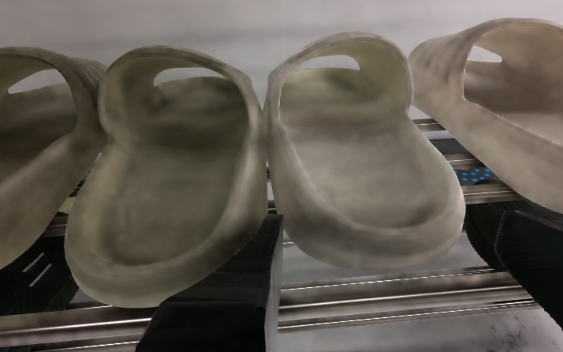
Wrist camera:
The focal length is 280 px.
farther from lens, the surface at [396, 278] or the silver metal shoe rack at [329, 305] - The surface at [396, 278]
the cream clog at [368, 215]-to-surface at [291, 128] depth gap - 0.076 metres
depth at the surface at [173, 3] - 0.424 metres
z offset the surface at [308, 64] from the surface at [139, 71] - 0.280 metres
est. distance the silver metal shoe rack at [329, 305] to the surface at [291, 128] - 0.127 metres
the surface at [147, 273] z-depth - 0.096 metres
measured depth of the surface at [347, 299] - 0.114 metres
